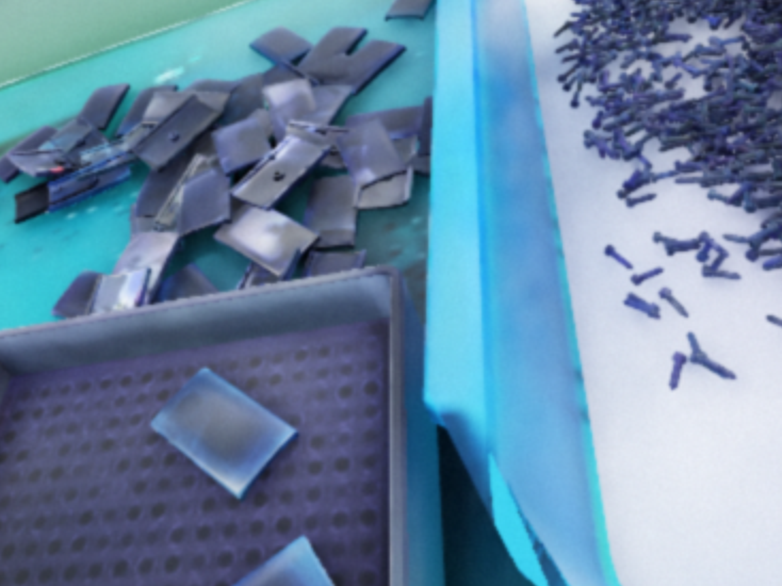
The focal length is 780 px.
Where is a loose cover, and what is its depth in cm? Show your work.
Location: (246, 431)
Edges: (196, 462), (249, 398)
Apparent size = √((249 - 196)² + (462 - 398)²) = 83 px
Physical size ≈ 1.5 cm
Depth = focal length · physical size / apparent size = 780 · 1.5 / 83 = 14.1 cm
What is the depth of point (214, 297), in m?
0.158
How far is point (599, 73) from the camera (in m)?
0.209
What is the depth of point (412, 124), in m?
0.228
